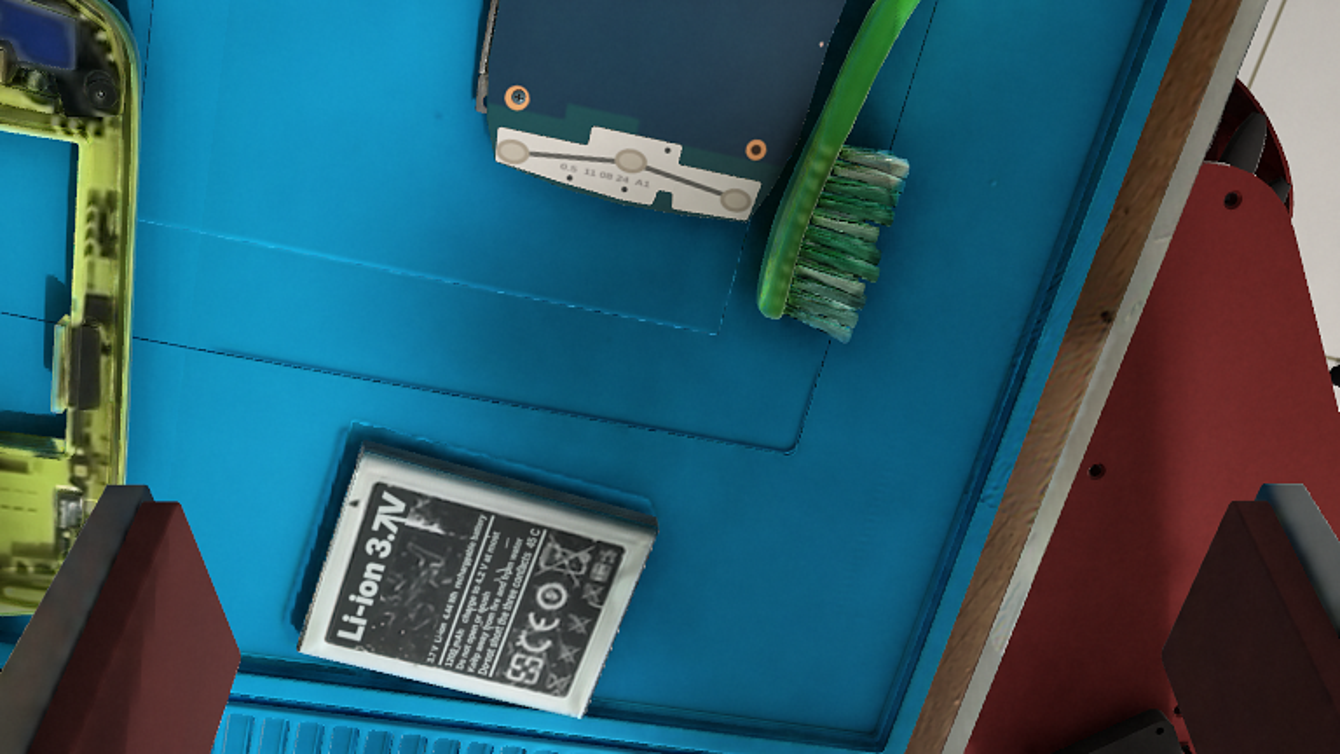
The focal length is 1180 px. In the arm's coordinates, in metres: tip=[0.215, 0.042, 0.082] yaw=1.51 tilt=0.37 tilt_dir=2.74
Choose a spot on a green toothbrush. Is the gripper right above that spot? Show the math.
Green toothbrush: at (831, 264)
Spot straight below the gripper: (614, 275)
Error right in the image ≈ 0.035 m
Error up in the image ≈ 0.004 m
Image right, in the arm's axes = (cos(yaw), sin(yaw)) = (cos(1.51), sin(1.51)) = (0.061, 0.998)
Image up, in the arm's axes = (-sin(yaw), cos(yaw)) = (-0.998, 0.061)
Move = error right × image right + error up × image up = 0.035 × (0.061, 0.998) + 0.004 × (-0.998, 0.061) = (-0.002, 0.035) m
New position = tip + move = (0.215, 0.042) + (-0.002, 0.035) = (0.213, 0.077) m
Length of the move = √((-0.002)² + 0.035²) = 0.035 m
Lined up (within 0.02 m)? 0.035 ≥ 0.02, so no
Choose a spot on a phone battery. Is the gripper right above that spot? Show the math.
Phone battery: at (435, 534)
Spot straight below the gripper: (614, 275)
Error right in the image ≈ -0.033 m
Error up in the image ≈ -0.045 m
Image right, in the arm's axes = (cos(yaw), sin(yaw)) = (cos(1.51), sin(1.51)) = (0.061, 0.998)
Image up, in the arm's axes = (-sin(yaw), cos(yaw)) = (-0.998, 0.061)
Move = error right × image right + error up × image up = -0.033 × (0.061, 0.998) + (-0.045) × (-0.998, 0.061) = (0.043, -0.036) m
New position = tip + move = (0.215, 0.042) + (0.043, -0.036) = (0.258, 0.006) m
Length of the move = √(0.043² + (-0.036)²) = 0.056 m
Lined up (within 0.02 m)? 0.056 ≥ 0.02, so no
